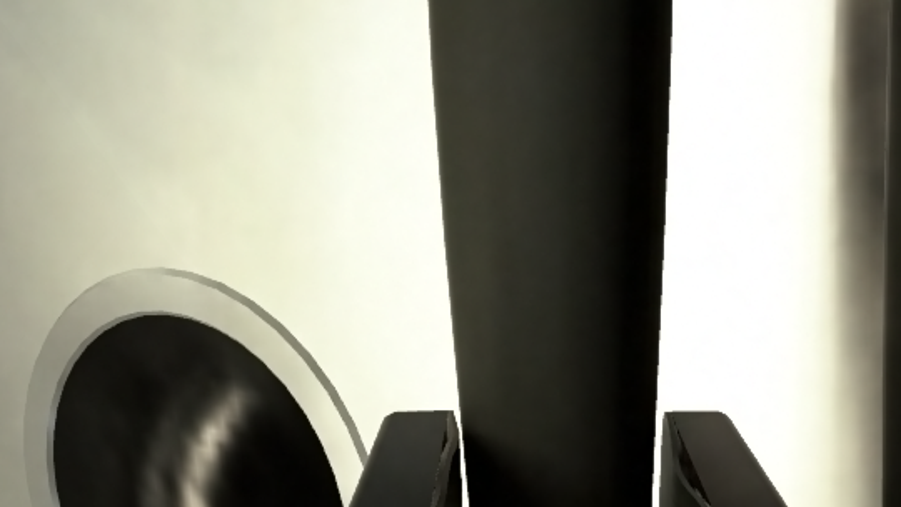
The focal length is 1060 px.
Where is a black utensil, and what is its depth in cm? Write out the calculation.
Location: (536, 339)
Opposite edges: (455, 365), (658, 365)
Span in pixels = 658 − 455 = 203 px
True span ≈ 1.9 cm
Distance = focal length × true span ÷ span in pixels = 1060 × 1.9 ÷ 203 = 9.9 cm
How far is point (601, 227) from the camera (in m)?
0.090
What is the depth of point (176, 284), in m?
0.212
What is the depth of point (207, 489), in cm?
22.3
